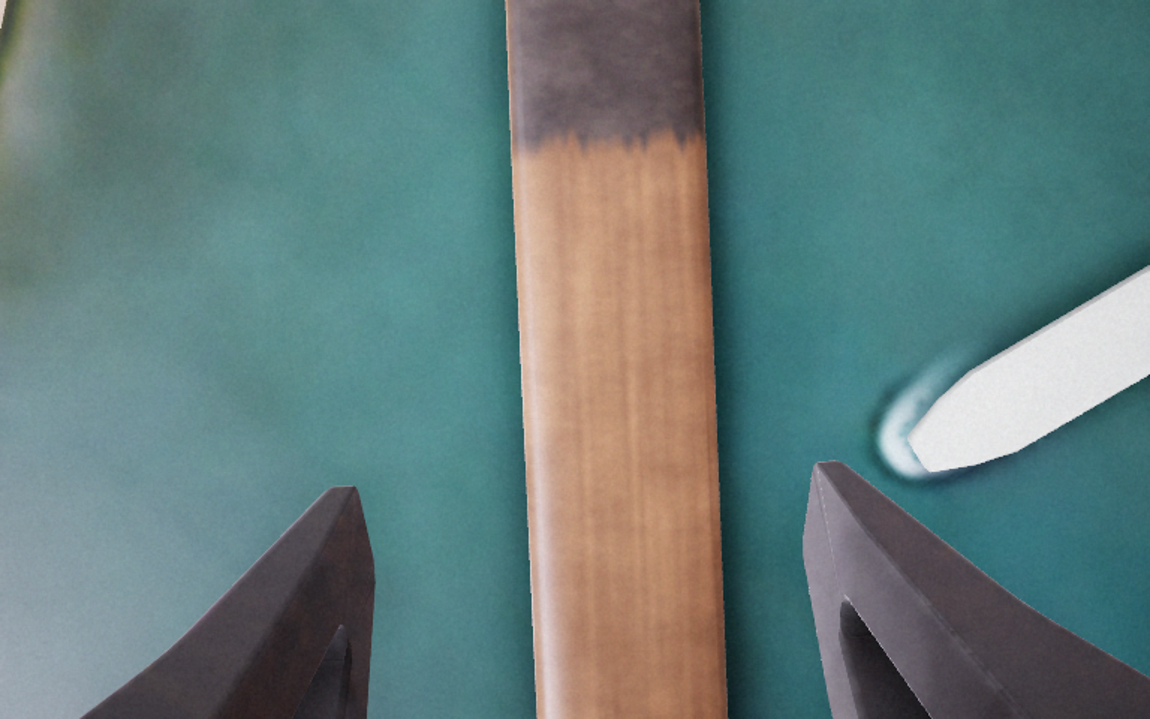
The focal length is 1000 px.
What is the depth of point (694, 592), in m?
0.14
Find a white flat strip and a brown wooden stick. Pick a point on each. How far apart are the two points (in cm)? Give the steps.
White flat strip: at (1026, 382), depth ≈ 13.8 cm
Brown wooden stick: at (598, 352), depth ≈ 13.5 cm
Difference across the image ≈ 5.9 cm
Depth difference = 13.8 - 13.5 = 0.3 cm
Straight-line distance = √(difference across the image² + depth difference²) = √(5.9² + 0.3²) = 5.9 cm
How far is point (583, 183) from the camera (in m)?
0.13
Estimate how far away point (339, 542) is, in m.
0.10
